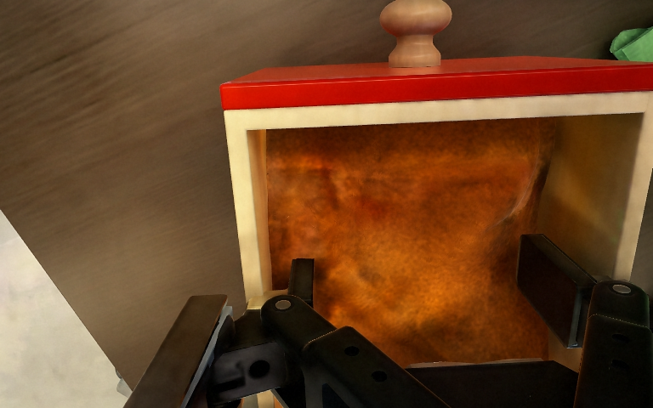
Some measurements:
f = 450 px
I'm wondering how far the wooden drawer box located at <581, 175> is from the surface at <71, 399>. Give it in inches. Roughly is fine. approx 53 inches
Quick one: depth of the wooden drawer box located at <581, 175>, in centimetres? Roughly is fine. It's 14 centimetres away.
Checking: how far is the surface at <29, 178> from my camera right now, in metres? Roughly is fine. Approximately 0.22 metres.
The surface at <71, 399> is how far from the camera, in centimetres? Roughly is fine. The depth is 116 centimetres.
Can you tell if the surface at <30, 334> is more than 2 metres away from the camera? no
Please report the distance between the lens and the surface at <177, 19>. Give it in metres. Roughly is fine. Roughly 0.20 metres from the viewpoint.
